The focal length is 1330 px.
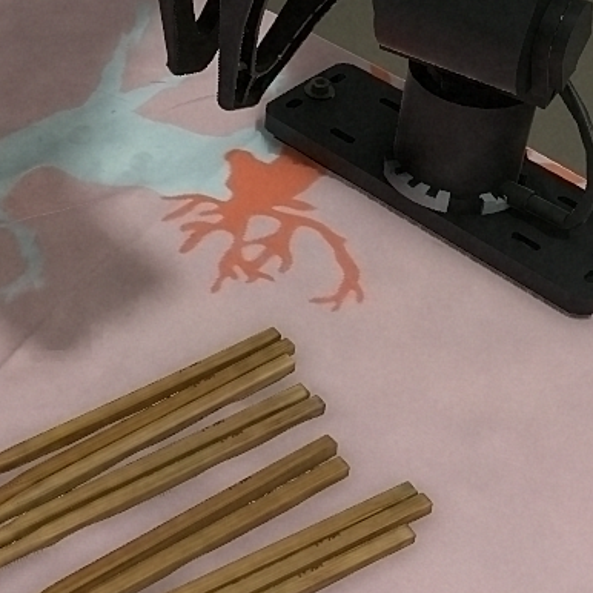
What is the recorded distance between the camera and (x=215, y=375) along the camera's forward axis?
550 millimetres

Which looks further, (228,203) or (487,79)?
(228,203)

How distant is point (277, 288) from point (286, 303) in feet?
0.035

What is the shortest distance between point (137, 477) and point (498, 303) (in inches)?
7.47

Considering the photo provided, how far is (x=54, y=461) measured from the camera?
51.0cm

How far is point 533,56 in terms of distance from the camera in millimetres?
550

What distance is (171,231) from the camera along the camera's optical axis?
0.624 meters

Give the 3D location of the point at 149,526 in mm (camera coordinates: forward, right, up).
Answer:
(500, -54, -85)

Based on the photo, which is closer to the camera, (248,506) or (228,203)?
(248,506)

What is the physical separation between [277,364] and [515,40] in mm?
165

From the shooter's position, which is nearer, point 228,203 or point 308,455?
point 308,455

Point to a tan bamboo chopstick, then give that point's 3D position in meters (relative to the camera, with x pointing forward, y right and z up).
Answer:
[268,337], at (0.569, -0.012, -0.017)

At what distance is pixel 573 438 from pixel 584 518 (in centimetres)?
3.9

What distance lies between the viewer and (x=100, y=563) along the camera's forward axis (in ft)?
1.568

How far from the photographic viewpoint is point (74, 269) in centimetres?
59.9

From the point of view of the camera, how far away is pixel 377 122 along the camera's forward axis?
2.216 feet

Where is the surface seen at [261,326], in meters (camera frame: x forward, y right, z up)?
(0.581, -0.015, -0.013)

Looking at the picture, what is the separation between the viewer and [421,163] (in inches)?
24.44
